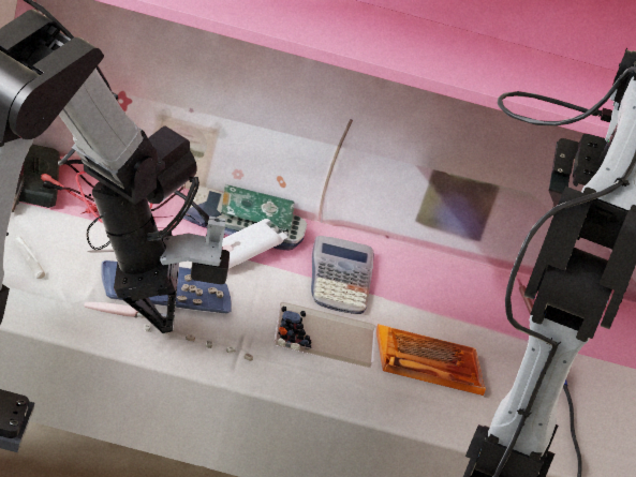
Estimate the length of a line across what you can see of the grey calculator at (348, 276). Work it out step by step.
Physical size ≈ 7.8 cm
Opposite edges: (312, 271), (370, 279)
Size in the image = sqrt((370 - 312)^2 + (279 - 271)^2) = 59 px
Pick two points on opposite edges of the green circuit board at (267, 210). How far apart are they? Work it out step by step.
Physical size ≈ 9.4 cm
Opposite edges: (223, 200), (292, 216)
Size in the image = sqrt((292 - 223)^2 + (216 - 200)^2) = 71 px
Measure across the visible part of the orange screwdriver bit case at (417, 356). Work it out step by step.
Physical size ≈ 13.1 cm
Opposite edges: (378, 347), (481, 372)
Size in the image = sqrt((481 - 378)^2 + (372 - 347)^2) = 106 px
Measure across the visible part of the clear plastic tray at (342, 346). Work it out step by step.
Physical size ≈ 12.5 cm
Opposite edges: (276, 322), (375, 347)
Size in the image = sqrt((375 - 276)^2 + (347 - 322)^2) = 102 px
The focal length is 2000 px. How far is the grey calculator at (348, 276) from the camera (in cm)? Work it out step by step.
Distance = focal length * physical size / size in the image = 2000 * 7.8 / 59 = 264.4 cm
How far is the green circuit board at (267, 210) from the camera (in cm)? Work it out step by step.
Distance = focal length * physical size / size in the image = 2000 * 9.4 / 71 = 264.8 cm
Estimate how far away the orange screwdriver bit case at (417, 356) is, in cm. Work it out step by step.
Distance = focal length * physical size / size in the image = 2000 * 13.1 / 106 = 247.2 cm
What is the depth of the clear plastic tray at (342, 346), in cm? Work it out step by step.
Distance = focal length * physical size / size in the image = 2000 * 12.5 / 102 = 245.1 cm
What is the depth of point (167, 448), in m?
2.396
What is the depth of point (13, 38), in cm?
200.4
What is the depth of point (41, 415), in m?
2.392
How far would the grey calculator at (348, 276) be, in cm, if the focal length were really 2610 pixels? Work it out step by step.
Distance = focal length * physical size / size in the image = 2610 * 7.8 / 59 = 345.1 cm
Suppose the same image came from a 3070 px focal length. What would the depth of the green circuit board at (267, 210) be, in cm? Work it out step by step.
Distance = focal length * physical size / size in the image = 3070 * 9.4 / 71 = 406.5 cm
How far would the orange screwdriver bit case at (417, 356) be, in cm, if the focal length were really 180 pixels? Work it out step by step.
Distance = focal length * physical size / size in the image = 180 * 13.1 / 106 = 22.2 cm
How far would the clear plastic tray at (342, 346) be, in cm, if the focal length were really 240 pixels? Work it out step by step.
Distance = focal length * physical size / size in the image = 240 * 12.5 / 102 = 29.4 cm
